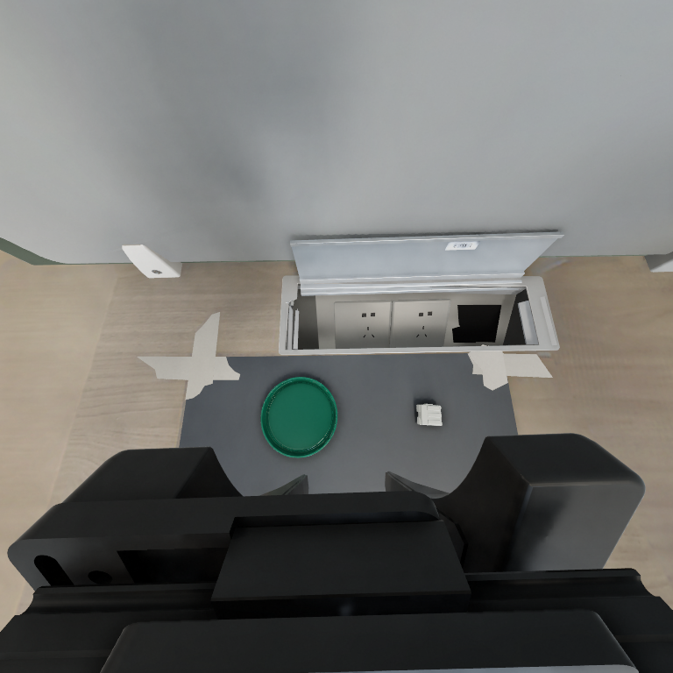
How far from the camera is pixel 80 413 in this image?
0.312 m

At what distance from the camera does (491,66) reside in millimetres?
146

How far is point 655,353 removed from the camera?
0.315m

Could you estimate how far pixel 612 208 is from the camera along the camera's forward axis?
25.2 cm

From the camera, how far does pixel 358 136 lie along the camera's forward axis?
184 millimetres

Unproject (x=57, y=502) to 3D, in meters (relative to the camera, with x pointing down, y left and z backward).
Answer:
(0.190, 0.320, -0.286)

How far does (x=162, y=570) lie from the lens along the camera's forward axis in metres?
0.039

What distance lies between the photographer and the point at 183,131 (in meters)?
0.180

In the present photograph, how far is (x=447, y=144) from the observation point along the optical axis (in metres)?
0.189

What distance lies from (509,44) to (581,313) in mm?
328

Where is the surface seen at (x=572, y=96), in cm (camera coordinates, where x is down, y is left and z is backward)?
(-15.4, -15.2, -16.1)

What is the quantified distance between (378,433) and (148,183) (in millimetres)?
340

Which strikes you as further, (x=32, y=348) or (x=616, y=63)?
(x=32, y=348)

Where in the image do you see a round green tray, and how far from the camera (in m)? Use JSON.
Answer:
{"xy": [302, 400], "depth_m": 0.306}

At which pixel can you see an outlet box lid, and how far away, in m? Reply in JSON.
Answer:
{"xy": [519, 253], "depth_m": 0.308}

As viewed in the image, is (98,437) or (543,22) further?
(98,437)

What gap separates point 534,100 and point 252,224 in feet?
0.817

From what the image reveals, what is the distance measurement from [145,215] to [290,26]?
0.719ft

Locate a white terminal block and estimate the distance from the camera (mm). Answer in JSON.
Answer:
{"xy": [430, 417], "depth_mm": 289}

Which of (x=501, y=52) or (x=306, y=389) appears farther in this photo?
(x=306, y=389)
